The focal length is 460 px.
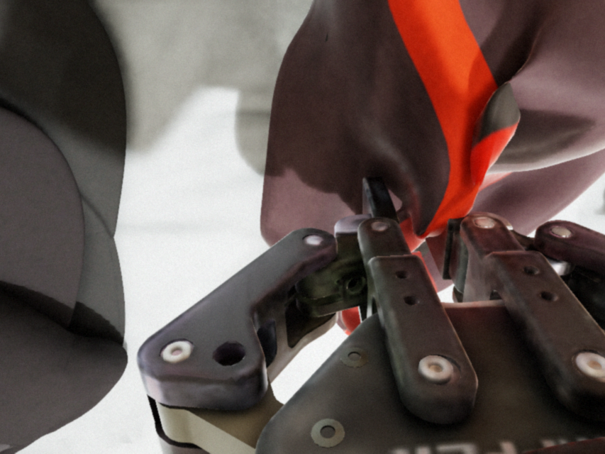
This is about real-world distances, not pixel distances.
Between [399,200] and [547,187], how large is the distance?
11.5cm

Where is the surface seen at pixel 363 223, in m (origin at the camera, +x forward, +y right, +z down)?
(0.127, 0.017, -0.001)

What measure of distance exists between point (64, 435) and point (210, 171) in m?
0.192

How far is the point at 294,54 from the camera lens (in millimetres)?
160

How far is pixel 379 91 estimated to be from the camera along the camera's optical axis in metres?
0.136

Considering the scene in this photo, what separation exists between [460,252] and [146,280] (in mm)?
184

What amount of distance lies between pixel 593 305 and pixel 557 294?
4.4cm

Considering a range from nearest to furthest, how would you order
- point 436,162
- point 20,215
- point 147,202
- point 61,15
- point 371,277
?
point 371,277 < point 436,162 < point 61,15 < point 20,215 < point 147,202

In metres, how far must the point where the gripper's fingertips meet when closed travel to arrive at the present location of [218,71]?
0.111

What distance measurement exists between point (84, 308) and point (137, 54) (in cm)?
13.5

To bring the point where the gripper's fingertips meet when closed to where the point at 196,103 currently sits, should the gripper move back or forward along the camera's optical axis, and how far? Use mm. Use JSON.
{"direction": "forward", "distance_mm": 54}

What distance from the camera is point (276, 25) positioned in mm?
216

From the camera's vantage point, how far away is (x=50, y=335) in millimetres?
217

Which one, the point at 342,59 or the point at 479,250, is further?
the point at 342,59

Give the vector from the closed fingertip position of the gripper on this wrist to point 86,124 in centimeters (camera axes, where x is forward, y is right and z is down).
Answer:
(3.7, -13.1, -3.6)

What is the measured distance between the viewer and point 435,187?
0.450ft

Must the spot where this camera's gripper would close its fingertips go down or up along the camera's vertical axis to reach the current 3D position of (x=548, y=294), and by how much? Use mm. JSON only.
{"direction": "down", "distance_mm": 23}

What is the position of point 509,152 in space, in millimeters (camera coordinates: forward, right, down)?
(156, 71, -26)

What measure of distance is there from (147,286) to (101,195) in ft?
0.194

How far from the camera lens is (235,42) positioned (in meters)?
0.213

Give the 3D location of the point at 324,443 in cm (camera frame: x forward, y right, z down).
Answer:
(6.9, 0.3, 3.2)

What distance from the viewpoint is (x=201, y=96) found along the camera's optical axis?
224 mm

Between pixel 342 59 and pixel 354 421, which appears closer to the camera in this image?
pixel 354 421

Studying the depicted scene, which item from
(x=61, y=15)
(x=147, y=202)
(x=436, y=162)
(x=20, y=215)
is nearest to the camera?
(x=436, y=162)

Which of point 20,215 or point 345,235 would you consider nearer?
point 345,235

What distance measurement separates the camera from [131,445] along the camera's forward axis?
29.9 centimetres

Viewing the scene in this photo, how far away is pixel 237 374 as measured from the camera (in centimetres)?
8.1
